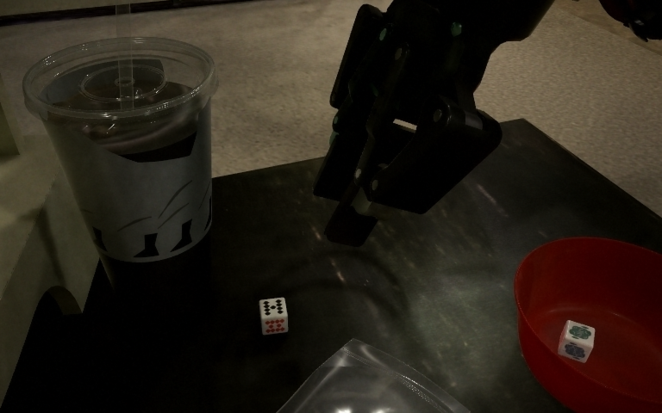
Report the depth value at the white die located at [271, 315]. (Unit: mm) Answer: 333 millimetres.
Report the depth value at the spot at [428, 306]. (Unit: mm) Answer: 365 millimetres.
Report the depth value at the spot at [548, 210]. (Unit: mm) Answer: 451 millimetres.
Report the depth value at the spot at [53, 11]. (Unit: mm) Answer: 1878 millimetres.
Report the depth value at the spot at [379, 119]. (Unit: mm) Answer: 250 millimetres.
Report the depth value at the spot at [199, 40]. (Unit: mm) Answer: 1748 millimetres.
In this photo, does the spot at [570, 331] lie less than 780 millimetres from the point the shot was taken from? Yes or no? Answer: yes
